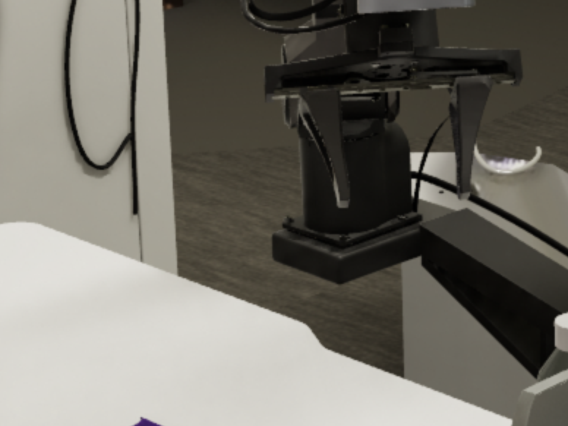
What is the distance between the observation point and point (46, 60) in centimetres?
258.0

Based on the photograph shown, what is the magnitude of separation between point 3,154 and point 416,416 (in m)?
0.974

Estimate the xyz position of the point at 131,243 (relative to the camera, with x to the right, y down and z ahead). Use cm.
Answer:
(-18.1, 3.6, 272.5)

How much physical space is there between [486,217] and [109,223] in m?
0.859

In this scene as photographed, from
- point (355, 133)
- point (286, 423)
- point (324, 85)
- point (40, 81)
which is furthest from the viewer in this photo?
point (40, 81)

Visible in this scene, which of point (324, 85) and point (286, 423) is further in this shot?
point (286, 423)

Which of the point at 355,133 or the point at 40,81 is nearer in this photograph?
the point at 355,133

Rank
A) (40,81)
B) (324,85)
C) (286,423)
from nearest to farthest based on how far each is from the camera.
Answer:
(324,85)
(286,423)
(40,81)

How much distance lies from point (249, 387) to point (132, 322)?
0.174 meters

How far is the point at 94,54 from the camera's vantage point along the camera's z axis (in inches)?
103.35

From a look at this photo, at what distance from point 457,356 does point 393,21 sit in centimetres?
185.7

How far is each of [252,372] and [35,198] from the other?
0.862 m

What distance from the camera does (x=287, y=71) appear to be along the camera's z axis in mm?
1473

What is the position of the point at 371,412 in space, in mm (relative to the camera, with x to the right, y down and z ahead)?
(65, 149, 1723)

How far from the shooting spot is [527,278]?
6.439 ft

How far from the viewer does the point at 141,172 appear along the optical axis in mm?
2708

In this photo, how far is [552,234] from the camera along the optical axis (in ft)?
10.856

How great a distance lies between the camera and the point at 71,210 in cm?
265.2

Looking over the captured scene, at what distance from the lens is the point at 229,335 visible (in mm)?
1877

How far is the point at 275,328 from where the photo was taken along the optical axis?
6.193ft

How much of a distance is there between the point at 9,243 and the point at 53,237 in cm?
4.1

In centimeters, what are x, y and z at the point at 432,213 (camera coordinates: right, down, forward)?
(13.1, 0.0, 203.7)
